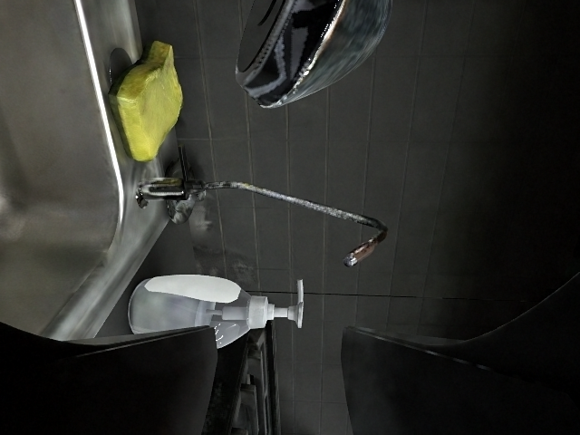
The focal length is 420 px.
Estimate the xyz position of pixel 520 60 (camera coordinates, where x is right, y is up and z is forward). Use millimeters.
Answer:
(249, 170, 456)

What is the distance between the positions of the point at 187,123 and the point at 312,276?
277 mm

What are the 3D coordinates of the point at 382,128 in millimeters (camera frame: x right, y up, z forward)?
(111, 107, 504)

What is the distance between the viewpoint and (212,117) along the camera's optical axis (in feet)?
1.681

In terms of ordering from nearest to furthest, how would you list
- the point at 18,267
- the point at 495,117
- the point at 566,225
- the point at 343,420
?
the point at 18,267, the point at 495,117, the point at 566,225, the point at 343,420

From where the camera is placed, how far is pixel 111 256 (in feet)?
1.199

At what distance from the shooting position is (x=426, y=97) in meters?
0.483

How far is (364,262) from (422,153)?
0.175 metres

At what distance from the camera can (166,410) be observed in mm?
73

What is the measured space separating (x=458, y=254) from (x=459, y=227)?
4.4 centimetres

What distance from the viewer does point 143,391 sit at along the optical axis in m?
0.063

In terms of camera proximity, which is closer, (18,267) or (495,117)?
(18,267)

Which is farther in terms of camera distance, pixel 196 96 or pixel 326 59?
pixel 196 96

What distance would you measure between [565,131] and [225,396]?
1.660 feet

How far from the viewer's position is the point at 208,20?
1.506 feet

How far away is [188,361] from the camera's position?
0.280 feet

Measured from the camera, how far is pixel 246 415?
627mm

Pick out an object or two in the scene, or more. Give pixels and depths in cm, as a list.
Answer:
- yellow sponge [152,81]: 36.7 cm
- small water filter tap [195,187]: 41.4 cm
